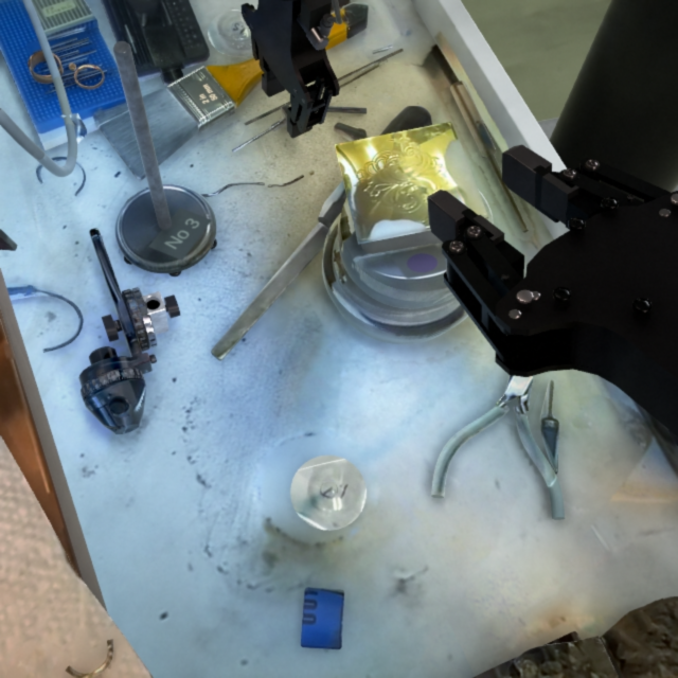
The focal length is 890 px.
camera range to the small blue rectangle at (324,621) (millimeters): 549
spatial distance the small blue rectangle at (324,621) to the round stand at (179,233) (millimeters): 288
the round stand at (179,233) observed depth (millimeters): 642
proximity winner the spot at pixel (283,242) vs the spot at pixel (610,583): spot at pixel (610,583)
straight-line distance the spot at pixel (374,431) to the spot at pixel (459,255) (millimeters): 302
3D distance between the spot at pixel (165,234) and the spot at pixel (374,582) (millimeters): 284
